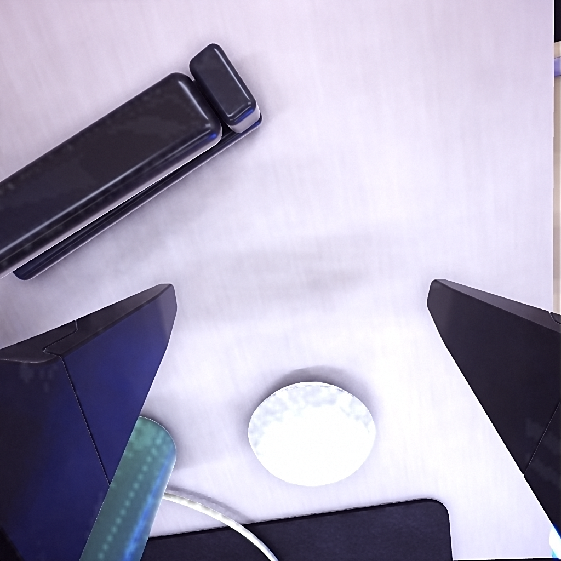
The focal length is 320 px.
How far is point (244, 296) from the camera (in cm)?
14.1
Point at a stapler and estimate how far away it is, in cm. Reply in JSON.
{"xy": [145, 132], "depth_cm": 9.5}
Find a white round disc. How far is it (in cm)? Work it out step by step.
Pixel: (304, 419)
Opposite edges: (254, 411), (367, 455)
Span in the image = sqrt((367 - 254)**2 + (455 - 411)**2) = 121 px
Real span ~ 5.1 cm
Depth = focal length * real span / span in the image = 320 * 5.1 / 121 = 13.5 cm
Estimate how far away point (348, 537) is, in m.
0.18
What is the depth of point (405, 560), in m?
0.18
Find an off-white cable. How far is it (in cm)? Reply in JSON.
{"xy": [215, 514], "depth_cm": 17.0}
